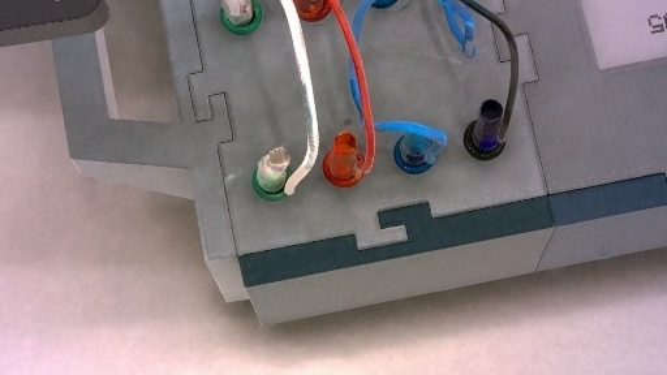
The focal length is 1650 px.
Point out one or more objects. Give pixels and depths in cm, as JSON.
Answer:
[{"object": "blue cable", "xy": [463, 39], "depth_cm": 51.0}, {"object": "red cable", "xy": [357, 61], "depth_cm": 45.1}, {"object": "black cable", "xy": [504, 30], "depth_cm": 46.7}, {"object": "white cable", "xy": [309, 160], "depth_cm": 46.3}]

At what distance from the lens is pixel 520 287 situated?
0.60m

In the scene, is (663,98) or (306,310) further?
(306,310)

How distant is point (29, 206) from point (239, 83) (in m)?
0.12

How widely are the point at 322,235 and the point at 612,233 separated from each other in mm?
101

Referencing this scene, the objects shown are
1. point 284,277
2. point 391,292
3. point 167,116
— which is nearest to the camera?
point 284,277

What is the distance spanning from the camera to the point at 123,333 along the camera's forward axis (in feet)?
1.97

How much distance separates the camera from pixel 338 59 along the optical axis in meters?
0.54

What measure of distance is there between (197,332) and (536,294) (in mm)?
124

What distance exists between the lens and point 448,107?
1.742ft

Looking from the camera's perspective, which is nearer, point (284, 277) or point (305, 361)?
point (284, 277)

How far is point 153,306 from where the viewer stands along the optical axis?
60.4cm

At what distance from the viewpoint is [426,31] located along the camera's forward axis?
53.7 cm

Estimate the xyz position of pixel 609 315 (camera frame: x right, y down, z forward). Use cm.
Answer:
(10.0, 4.7, 60.2)

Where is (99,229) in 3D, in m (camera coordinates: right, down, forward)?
(-0.086, 0.016, 0.611)

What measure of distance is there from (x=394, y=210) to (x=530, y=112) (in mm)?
54

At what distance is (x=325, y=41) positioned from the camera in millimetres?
537

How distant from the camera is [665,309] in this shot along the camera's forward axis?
603 mm
